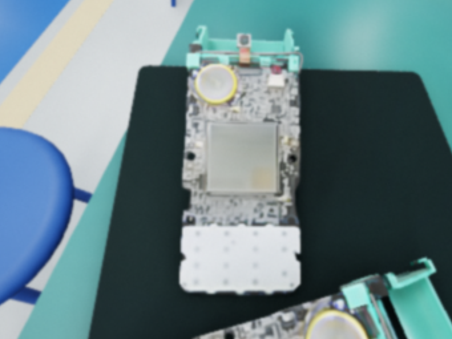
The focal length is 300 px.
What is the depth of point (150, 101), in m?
0.221
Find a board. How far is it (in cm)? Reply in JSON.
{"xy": [241, 152], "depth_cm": 17.2}
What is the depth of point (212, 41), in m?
0.233
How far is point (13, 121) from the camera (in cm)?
101.1
